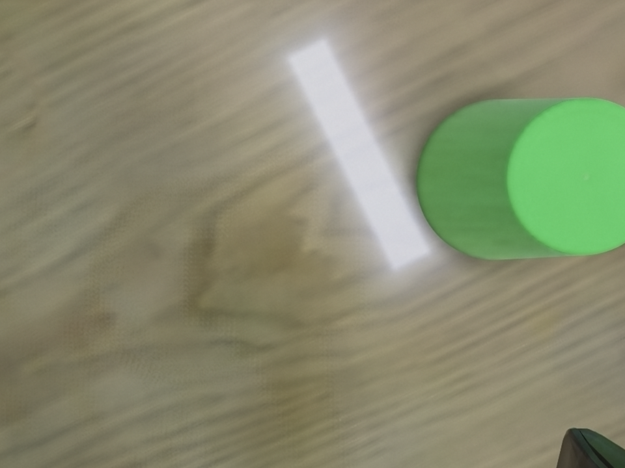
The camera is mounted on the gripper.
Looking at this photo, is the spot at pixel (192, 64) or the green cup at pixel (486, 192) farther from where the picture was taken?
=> spot at pixel (192, 64)
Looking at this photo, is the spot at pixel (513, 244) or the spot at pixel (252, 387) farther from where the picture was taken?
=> spot at pixel (252, 387)
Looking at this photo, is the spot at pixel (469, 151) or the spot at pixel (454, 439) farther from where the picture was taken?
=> spot at pixel (454, 439)
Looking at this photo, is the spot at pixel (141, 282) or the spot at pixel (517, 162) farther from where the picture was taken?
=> spot at pixel (141, 282)
